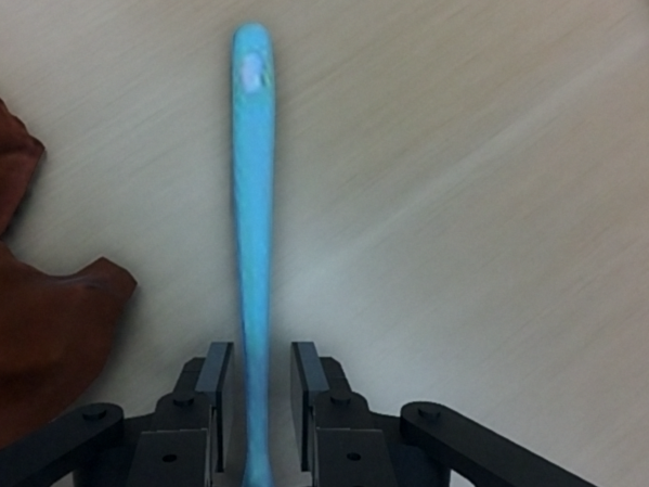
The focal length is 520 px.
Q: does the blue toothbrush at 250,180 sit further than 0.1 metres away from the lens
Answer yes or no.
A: Yes.
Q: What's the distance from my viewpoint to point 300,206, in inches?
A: Around 7.0 inches.
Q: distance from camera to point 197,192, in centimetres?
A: Close to 17.6 centimetres.
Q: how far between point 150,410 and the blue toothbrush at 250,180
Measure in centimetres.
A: Approximately 8.0 centimetres.
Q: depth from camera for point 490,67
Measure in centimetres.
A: I'd say 20.1 centimetres.
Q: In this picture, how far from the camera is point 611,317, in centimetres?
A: I'd say 18.2 centimetres.
